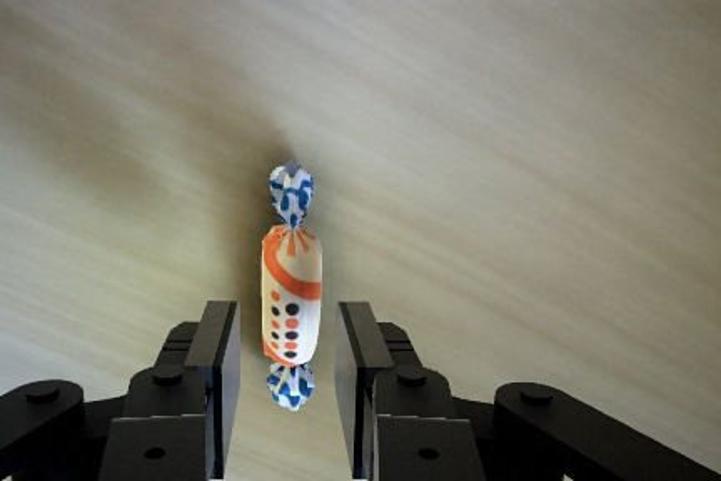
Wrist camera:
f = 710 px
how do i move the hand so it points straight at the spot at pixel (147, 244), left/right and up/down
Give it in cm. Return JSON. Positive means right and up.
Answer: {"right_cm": -3.4, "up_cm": 1.7}
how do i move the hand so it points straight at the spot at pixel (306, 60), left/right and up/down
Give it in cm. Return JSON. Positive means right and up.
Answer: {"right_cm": 0.4, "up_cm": 6.2}
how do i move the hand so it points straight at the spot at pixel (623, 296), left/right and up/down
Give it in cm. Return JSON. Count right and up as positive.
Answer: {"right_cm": 8.8, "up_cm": 0.2}
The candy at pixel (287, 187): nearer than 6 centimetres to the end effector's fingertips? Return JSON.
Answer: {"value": true}
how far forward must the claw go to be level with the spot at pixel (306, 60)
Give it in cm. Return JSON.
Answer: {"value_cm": 1.0}
